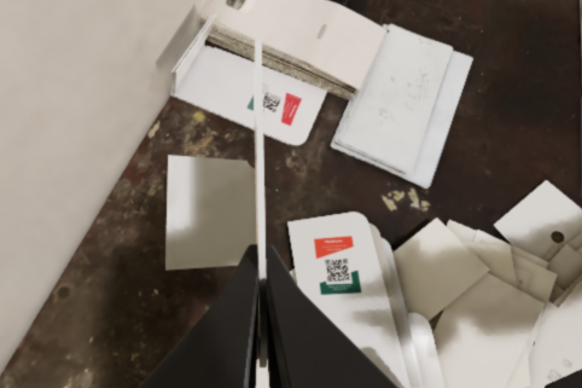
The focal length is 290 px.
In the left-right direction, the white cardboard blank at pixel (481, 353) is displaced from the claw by 248 mm to the right.
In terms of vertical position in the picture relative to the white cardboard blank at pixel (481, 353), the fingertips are further up.
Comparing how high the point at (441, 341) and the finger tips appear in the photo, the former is lower.
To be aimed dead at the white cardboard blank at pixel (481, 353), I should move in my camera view down.
